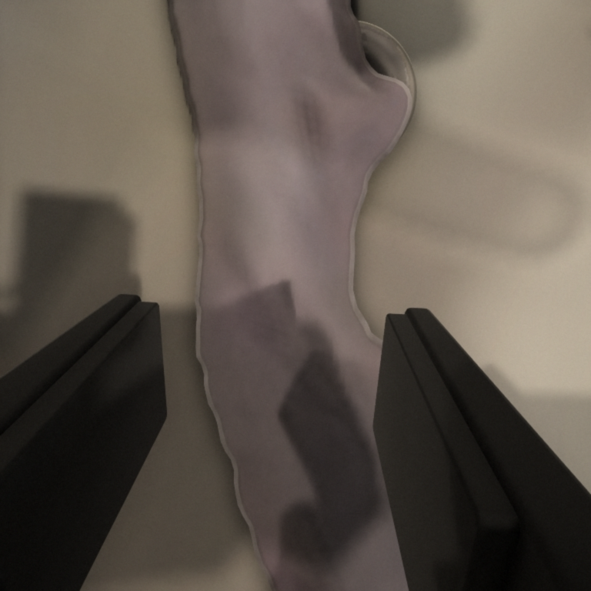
Say which of the surface at 178,82 and the surface at 361,266 is closer to the gripper's fingertips.
[A] the surface at 178,82
[B] the surface at 361,266
=> B
sideways and vertical correction to aim the gripper at the surface at 292,172?
[A] right: 1 mm, up: 27 mm
[B] right: 1 mm, down: 27 mm
=> A
How far in the gripper's pointing direction does the surface at 292,172 lie beyond the fingertips?
[A] 141 mm
[B] 37 mm
[C] 277 mm
[D] 72 mm
=> D
